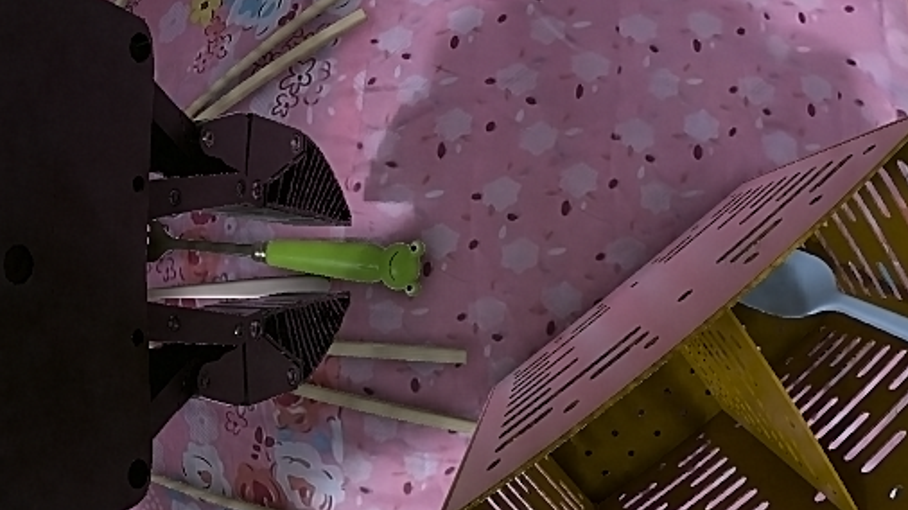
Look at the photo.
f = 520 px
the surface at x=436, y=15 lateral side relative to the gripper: right
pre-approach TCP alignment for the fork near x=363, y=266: right: 0.6 centimeters, then down: 0.4 centimeters
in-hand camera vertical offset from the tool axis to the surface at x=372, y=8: up: 12.5 centimeters
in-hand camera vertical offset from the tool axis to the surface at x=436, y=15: up: 11.7 centimeters
